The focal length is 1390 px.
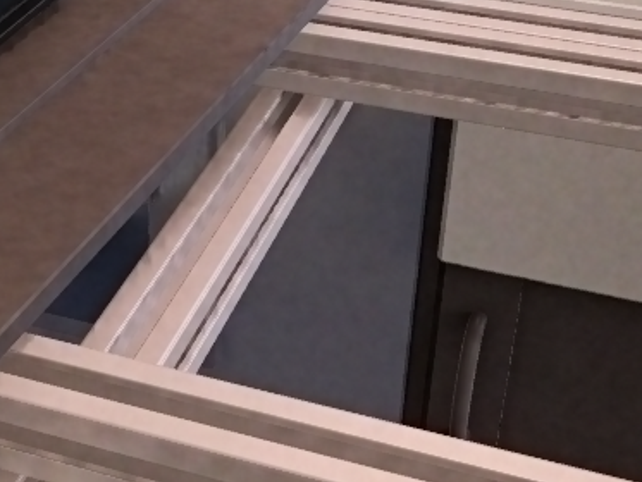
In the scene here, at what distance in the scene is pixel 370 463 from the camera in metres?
0.26

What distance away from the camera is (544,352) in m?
0.66

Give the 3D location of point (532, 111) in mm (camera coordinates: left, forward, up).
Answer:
(-57, 388, 35)

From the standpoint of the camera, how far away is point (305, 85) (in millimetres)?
403

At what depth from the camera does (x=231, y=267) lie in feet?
1.12

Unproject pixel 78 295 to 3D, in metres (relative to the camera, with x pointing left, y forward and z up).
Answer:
(0.125, 0.711, -0.028)

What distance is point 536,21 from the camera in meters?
0.41

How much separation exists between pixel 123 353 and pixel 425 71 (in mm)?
129

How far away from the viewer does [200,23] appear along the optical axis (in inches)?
14.97

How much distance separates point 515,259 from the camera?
2.009ft

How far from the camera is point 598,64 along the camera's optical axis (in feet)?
1.28

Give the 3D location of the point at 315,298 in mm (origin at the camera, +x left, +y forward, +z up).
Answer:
(3, 682, -28)

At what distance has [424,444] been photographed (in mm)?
256
